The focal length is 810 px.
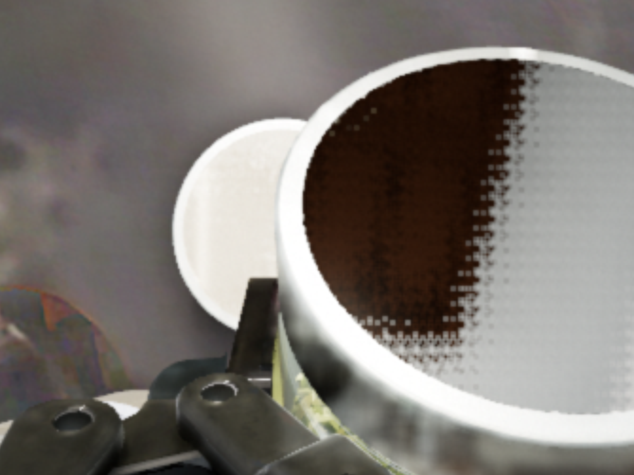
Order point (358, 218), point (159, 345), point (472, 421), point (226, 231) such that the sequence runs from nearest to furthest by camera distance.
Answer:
point (472, 421) → point (358, 218) → point (226, 231) → point (159, 345)

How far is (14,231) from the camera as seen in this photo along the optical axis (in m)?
0.33

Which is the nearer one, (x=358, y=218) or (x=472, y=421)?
(x=472, y=421)

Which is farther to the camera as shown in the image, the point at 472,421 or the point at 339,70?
the point at 339,70

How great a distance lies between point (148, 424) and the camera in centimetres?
11.6

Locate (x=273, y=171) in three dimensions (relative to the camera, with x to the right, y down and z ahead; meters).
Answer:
(-0.015, -0.023, 0.287)

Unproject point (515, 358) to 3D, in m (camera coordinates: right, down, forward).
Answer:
(0.025, 0.015, 0.100)

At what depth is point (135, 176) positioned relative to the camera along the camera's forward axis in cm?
31.7

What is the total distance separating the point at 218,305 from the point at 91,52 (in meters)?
0.12

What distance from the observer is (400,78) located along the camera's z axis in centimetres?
13.6

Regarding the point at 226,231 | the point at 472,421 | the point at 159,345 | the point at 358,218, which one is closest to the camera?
the point at 472,421

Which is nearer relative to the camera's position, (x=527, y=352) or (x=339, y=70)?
(x=527, y=352)

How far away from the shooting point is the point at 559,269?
0.11 meters

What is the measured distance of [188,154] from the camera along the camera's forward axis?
0.31m

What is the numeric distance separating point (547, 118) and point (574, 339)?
1.71 inches

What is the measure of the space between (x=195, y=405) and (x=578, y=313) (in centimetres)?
5.3

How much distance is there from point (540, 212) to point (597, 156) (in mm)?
17

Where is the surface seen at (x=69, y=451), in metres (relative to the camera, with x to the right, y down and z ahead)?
(-0.030, 0.026, 0.102)

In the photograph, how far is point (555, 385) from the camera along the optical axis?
97mm

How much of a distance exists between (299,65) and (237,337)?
0.19 m

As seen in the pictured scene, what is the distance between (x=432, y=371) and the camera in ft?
0.32

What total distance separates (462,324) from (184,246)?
200 millimetres

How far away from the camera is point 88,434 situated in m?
0.10
